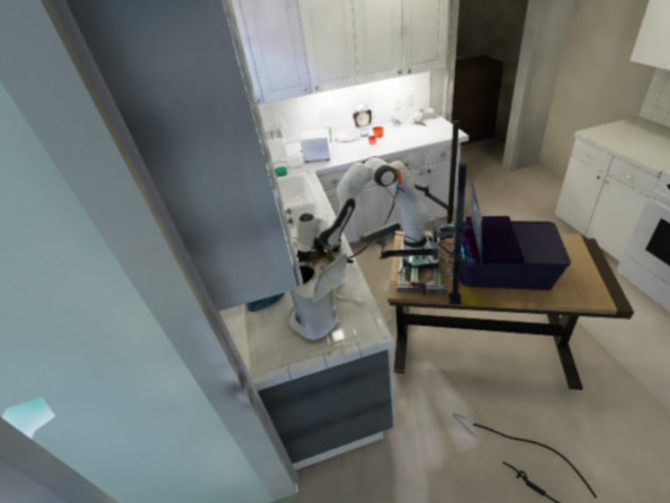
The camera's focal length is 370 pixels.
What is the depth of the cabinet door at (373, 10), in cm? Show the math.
True size ≈ 38.0 cm
Edges: (352, 12), (401, 8)
Size in the image = √((401 - 352)² + (12 - 8)²) = 49 px
Depth = focal length × true size / size in the image = 370 × 38.0 / 49 = 286.9 cm
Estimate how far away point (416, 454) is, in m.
2.110
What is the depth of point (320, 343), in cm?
166.4
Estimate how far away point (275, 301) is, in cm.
188.6
